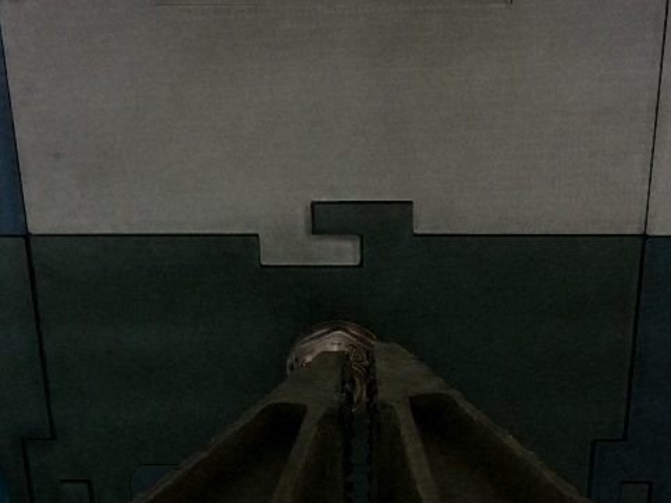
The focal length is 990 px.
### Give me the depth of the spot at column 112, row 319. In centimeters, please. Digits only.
16.6

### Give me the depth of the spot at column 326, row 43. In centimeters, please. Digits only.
14.9

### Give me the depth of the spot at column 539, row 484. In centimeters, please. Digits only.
10.0

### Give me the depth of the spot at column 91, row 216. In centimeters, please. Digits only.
16.0

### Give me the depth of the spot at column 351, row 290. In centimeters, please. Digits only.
16.2

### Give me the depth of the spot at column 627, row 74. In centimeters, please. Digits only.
14.9

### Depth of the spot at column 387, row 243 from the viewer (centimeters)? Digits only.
15.9

